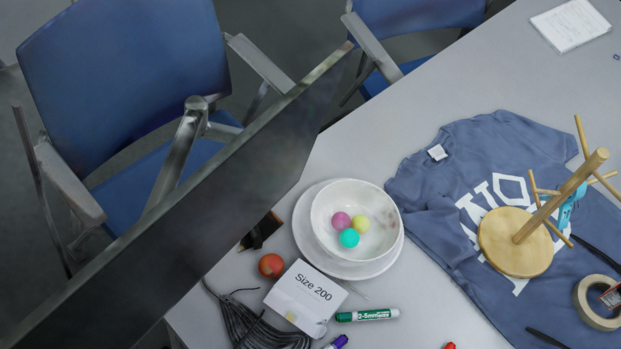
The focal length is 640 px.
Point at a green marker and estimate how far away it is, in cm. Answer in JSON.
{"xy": [386, 314], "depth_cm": 120.2}
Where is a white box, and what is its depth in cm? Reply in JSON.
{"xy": [316, 302], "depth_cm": 117.6}
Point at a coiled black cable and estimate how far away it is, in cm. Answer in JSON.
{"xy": [233, 308], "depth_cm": 117.0}
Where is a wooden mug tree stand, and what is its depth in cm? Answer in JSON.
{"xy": [523, 246], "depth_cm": 133.0}
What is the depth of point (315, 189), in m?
1.312
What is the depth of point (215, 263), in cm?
103.5
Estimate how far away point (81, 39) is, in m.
1.353
